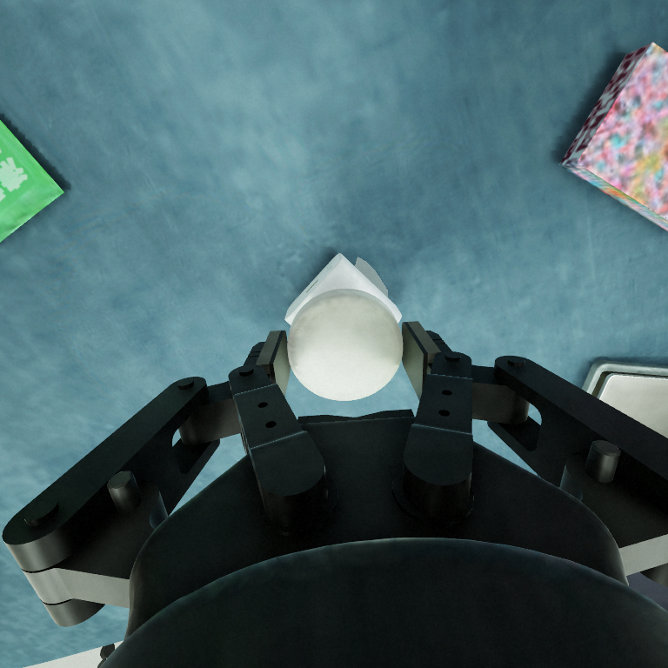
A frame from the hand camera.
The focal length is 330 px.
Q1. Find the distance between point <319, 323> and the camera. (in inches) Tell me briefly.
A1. 6 inches or so.

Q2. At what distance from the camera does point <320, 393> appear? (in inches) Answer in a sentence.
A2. Its depth is about 6 inches.

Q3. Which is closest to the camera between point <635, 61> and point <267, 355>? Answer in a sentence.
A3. It looks like point <267, 355> is nearer.

